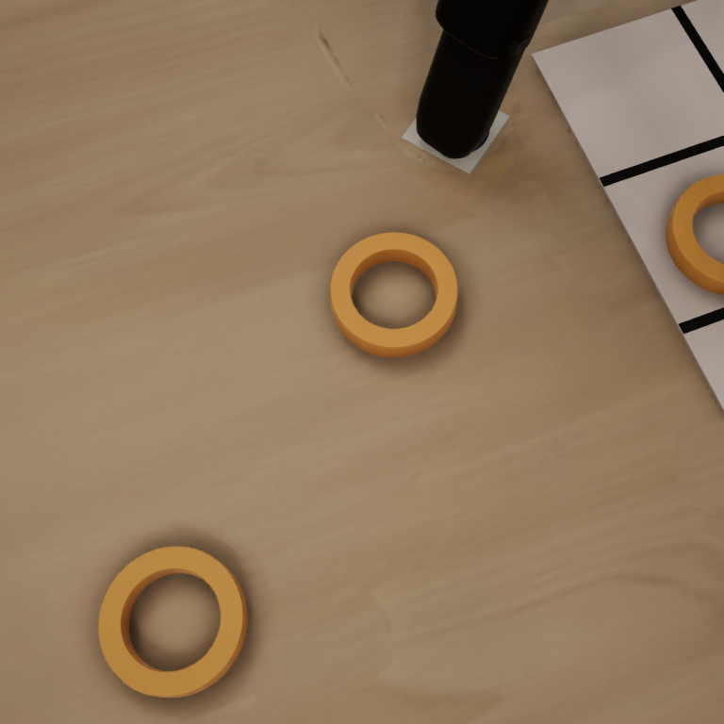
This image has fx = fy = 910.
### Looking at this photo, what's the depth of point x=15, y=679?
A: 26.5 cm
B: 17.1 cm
A

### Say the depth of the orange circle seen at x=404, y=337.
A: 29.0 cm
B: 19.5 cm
A

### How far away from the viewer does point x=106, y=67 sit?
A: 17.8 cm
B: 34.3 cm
B

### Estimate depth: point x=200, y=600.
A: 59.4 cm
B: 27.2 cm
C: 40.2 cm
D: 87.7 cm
B

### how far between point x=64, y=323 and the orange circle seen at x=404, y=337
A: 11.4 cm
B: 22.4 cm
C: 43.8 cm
A

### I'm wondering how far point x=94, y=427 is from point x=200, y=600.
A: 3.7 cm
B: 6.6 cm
B

